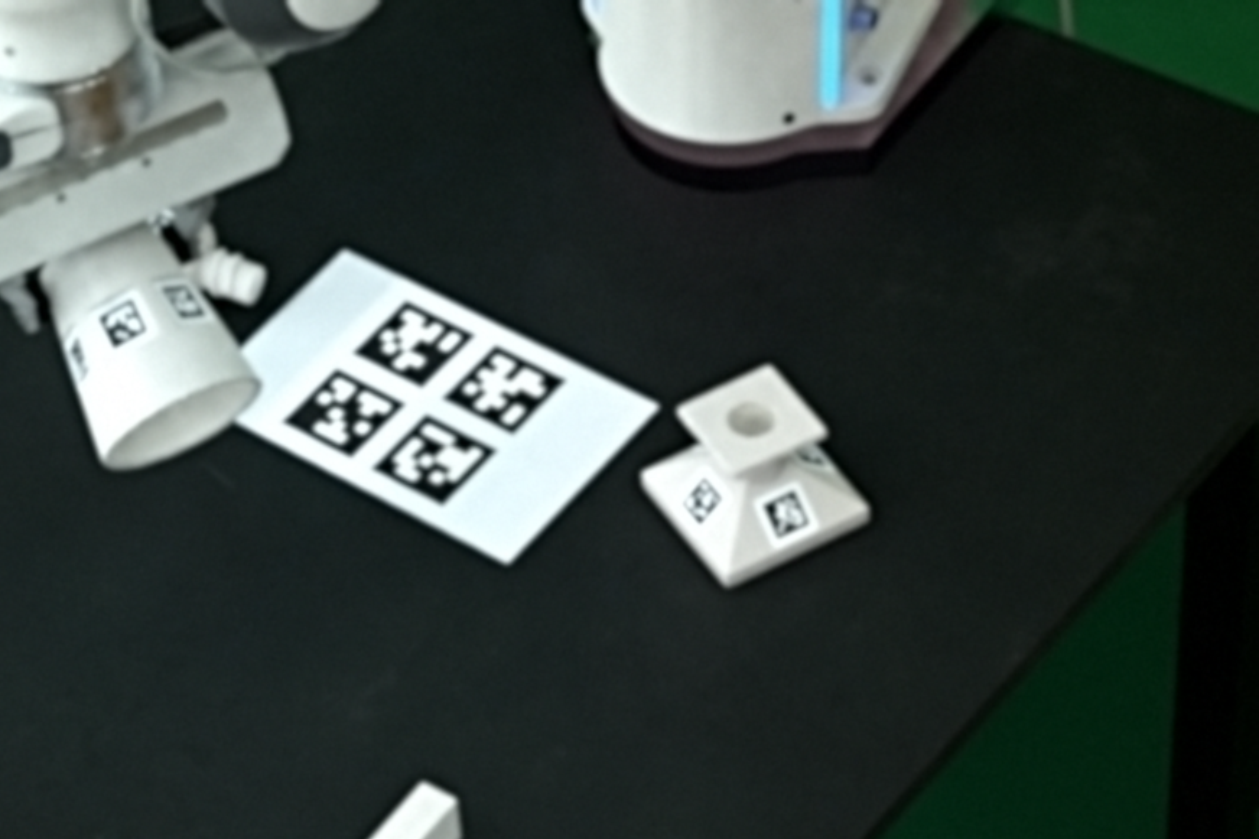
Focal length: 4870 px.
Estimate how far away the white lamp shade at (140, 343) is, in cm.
237.1
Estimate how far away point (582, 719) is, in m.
2.399
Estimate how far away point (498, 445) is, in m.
2.525
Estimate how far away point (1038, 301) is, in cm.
255.9
